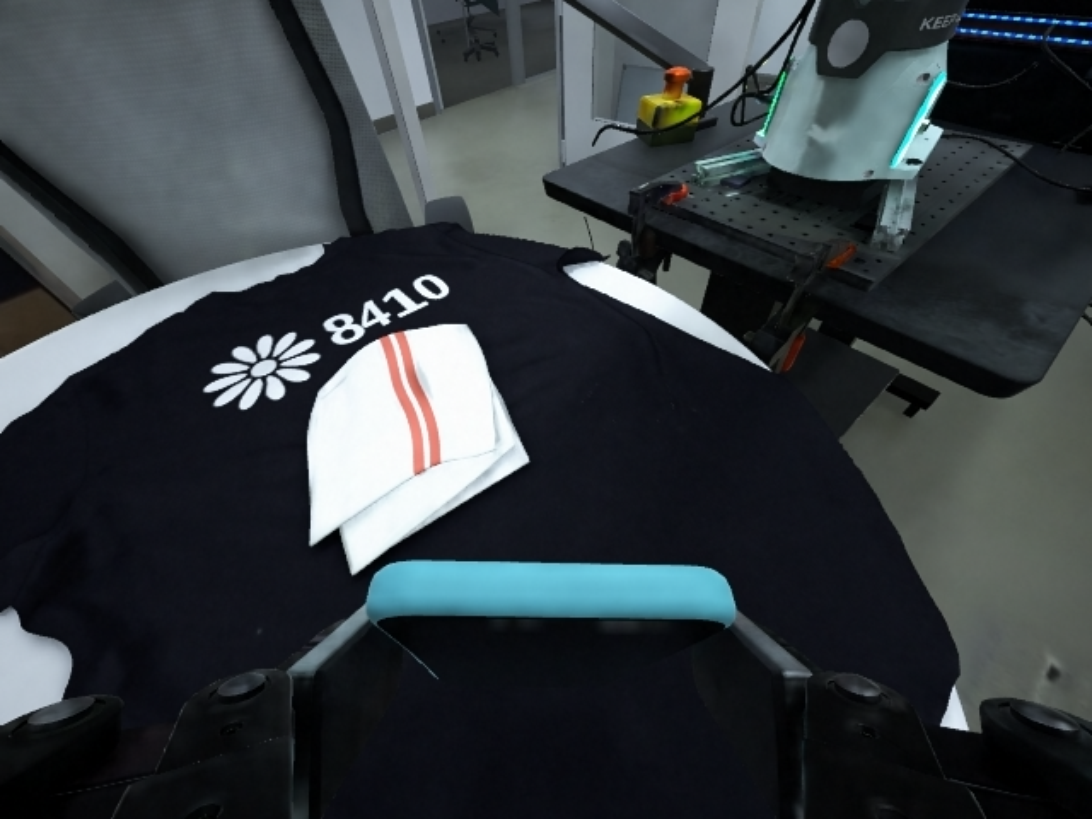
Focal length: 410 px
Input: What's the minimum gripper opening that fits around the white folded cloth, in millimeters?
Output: Roughly 166 millimeters.
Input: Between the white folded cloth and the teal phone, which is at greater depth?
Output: The white folded cloth is the more distant one.
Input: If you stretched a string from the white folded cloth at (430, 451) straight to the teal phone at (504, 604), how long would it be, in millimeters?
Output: Roughly 270 millimeters.
